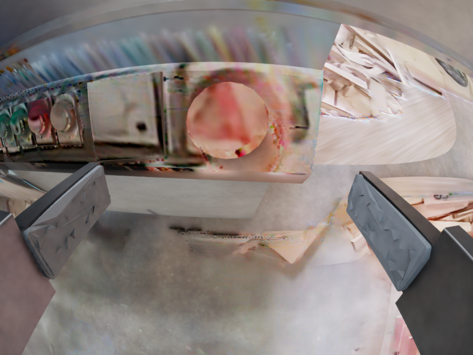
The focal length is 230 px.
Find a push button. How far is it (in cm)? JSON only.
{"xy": [64, 122], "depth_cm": 15.2}
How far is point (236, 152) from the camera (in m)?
0.147
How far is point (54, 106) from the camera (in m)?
0.147
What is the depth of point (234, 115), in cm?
13.3
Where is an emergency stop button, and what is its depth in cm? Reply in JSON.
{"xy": [231, 112], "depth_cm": 13.3}
